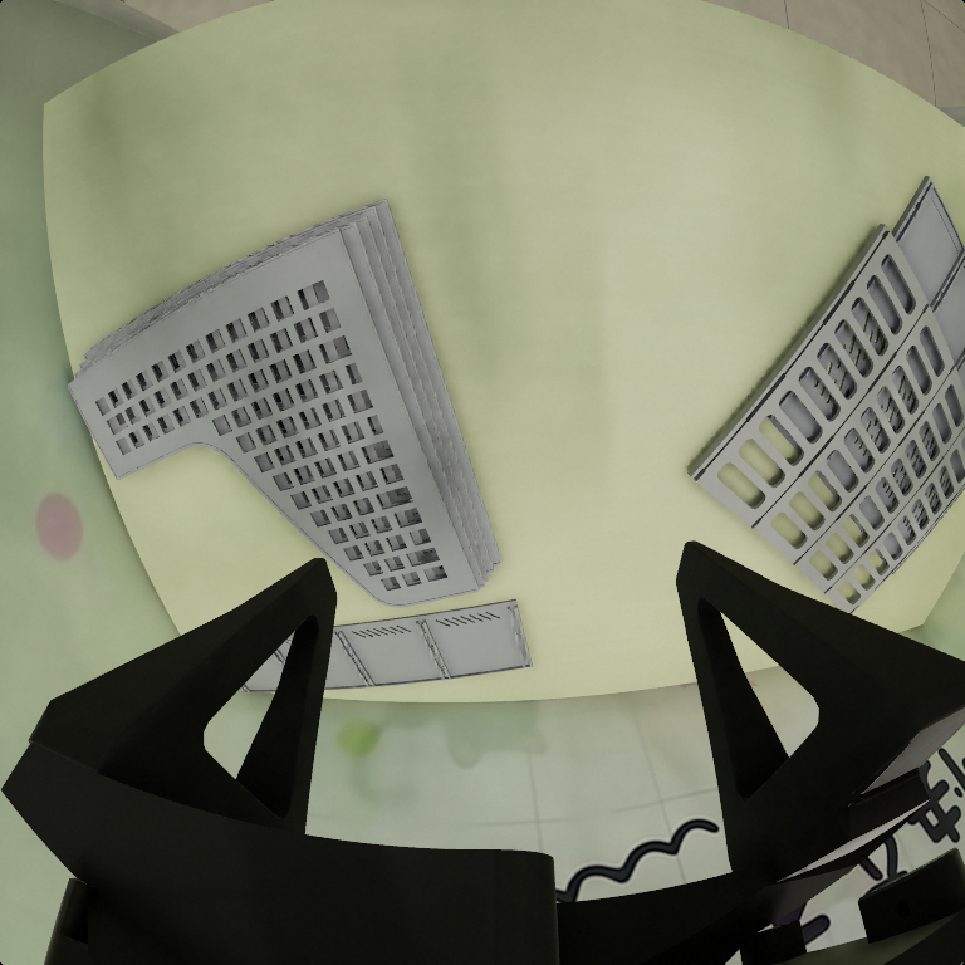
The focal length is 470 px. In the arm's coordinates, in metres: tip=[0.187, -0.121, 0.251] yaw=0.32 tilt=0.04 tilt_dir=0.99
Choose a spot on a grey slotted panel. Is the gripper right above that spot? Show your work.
Grey slotted panel: pixel (837, 431)
Going straight down, the gripper lands at: (486, 363)
Error right in the image ≈ 0.268 m
Error up in the image ≈ -0.050 m
Image right, in the arm's axes = (cos(yaw), sin(yaw)) = (cos(0.32), sin(0.32)) = (0.949, 0.315)
Image up, in the arm's axes = (-sin(yaw), cos(yaw)) = (-0.315, 0.949)
Move = error right · image right + error up · image up = 0.268 · (0.949, 0.315) + (-0.050) · (-0.315, 0.949) = (0.270, 0.037) m
Target = tip + move = (0.187, -0.121) + (0.270, 0.037) = (0.457, -0.084) m
Distance to move = √(0.270² + 0.037²) = 0.273 m
Lined up (within 0.02 m)? 0.273 ≥ 0.02, so no
